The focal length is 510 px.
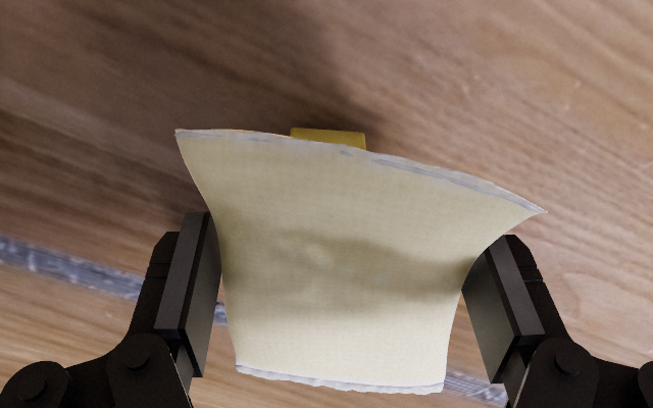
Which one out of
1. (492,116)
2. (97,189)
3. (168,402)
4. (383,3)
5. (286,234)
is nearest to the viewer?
(168,402)

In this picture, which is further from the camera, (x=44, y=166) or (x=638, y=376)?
(x=44, y=166)

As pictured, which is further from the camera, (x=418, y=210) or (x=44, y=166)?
(x=44, y=166)

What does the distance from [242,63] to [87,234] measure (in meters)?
0.104

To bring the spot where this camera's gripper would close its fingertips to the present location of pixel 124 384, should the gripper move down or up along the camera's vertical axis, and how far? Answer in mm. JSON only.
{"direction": "down", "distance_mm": 26}

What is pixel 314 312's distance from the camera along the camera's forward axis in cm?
14.1

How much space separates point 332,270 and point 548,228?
0.117 meters

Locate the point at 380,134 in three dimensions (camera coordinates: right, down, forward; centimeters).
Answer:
(1.8, -2.4, 17.3)

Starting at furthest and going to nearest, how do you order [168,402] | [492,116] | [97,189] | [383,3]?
[97,189] > [492,116] > [383,3] > [168,402]

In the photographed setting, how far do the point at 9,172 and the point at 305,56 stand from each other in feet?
0.385

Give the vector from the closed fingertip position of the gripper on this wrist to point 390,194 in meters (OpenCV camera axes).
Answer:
(0.009, -0.010, -0.040)

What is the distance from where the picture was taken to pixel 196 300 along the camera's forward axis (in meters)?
0.116

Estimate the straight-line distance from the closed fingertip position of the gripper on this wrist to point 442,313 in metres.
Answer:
0.037

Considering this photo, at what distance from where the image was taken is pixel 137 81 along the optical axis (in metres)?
0.158

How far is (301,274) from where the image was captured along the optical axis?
0.132 metres

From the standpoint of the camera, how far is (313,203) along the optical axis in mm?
108

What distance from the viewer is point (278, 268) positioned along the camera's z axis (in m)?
0.131

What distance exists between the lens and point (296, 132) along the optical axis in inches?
6.60

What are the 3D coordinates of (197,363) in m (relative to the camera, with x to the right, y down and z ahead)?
(-0.030, 0.037, 0.117)

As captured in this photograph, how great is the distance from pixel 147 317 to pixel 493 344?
0.259 feet

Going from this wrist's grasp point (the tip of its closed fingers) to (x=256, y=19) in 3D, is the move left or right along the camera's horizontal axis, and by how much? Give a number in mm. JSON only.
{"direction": "left", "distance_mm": 24}

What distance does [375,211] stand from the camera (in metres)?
0.105

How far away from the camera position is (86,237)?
20.7 centimetres

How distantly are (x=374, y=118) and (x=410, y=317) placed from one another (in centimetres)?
6.6

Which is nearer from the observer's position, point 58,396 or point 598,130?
point 58,396

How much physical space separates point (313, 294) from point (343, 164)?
5.0 cm

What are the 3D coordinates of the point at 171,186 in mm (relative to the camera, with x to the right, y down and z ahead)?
(-57, -7, 188)
